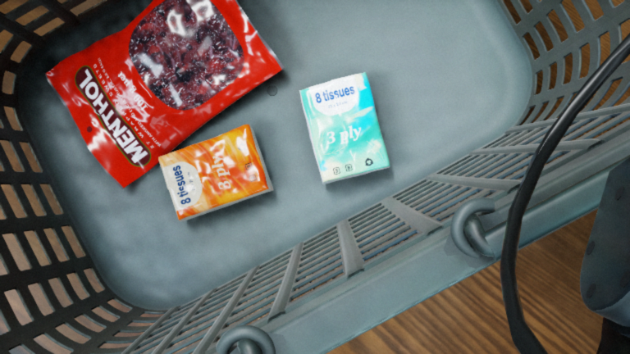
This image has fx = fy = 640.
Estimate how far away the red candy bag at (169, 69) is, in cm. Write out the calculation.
Actual span ≈ 15.6 cm
Edges: (80, 133), (246, 15)
Apparent span = √((246 − 80)² + (133 − 15)²) = 204 px
Distance from the camera = focal length × actual span ÷ apparent span = 640 × 15.6 ÷ 204 = 48.9 cm
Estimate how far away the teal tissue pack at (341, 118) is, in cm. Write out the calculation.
Actual span ≈ 7.2 cm
Edges: (331, 79), (356, 175)
Apparent span = √((356 − 331)² + (175 − 79)²) = 99 px
Distance from the camera = focal length × actual span ÷ apparent span = 640 × 7.2 ÷ 99 = 46.5 cm
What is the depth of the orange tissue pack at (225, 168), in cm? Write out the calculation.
Actual span ≈ 7.4 cm
Edges: (167, 189), (262, 156)
Apparent span = √((262 − 167)² + (189 − 156)²) = 101 px
Distance from the camera = focal length × actual span ÷ apparent span = 640 × 7.4 ÷ 101 = 46.9 cm
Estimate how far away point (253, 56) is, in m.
0.468
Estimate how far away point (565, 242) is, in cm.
49.6
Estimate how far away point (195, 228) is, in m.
0.488
